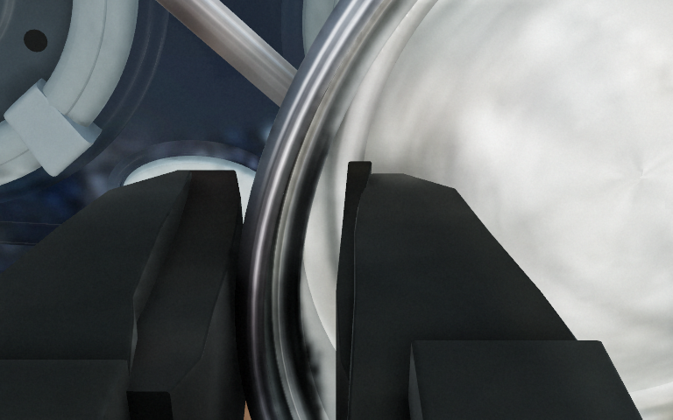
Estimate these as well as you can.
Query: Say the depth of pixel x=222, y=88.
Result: Close to 14.5 centimeters.
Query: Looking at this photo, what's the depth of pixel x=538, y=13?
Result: 8.7 centimeters or so.
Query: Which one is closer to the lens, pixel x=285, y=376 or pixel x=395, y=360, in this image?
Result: Pixel x=395, y=360, by the look of it.
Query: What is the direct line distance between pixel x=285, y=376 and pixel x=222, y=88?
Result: About 8.3 centimeters, straight-line.
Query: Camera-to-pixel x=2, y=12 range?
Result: 13.3 centimeters or so.
